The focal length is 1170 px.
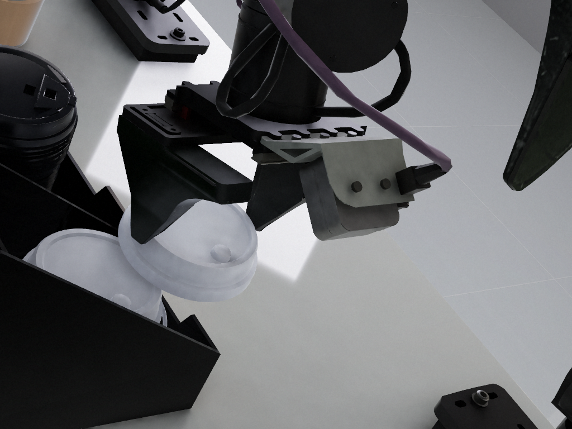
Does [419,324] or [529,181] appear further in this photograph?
[419,324]

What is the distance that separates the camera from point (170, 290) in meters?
0.70

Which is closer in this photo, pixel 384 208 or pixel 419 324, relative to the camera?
pixel 384 208

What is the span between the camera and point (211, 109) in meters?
0.65

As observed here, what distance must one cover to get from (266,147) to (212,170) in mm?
31

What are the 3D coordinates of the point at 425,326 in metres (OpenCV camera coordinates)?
(0.110, 0.088, 0.917)

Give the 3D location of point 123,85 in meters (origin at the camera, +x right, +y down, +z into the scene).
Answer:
(-0.140, -0.111, 1.007)

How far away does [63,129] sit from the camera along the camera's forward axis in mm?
732

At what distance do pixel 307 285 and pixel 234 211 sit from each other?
158 millimetres

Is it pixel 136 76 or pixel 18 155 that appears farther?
pixel 136 76

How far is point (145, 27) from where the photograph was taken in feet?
3.43

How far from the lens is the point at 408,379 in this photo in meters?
0.85

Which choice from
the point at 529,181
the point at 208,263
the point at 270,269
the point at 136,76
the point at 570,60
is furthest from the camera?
the point at 136,76

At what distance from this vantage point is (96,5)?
3.599 feet

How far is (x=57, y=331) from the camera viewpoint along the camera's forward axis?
60.5cm

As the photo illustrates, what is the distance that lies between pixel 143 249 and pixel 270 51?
157mm

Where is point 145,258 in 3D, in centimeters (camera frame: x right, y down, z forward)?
(-8.5, 2.6, 70.5)

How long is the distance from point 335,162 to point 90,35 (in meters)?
0.53

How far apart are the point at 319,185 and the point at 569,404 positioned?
0.754 ft

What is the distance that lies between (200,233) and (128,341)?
104 mm

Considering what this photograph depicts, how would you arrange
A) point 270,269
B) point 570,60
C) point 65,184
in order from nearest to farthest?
point 570,60, point 65,184, point 270,269

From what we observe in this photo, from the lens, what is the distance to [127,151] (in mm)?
667

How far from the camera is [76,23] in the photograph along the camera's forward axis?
1.06m
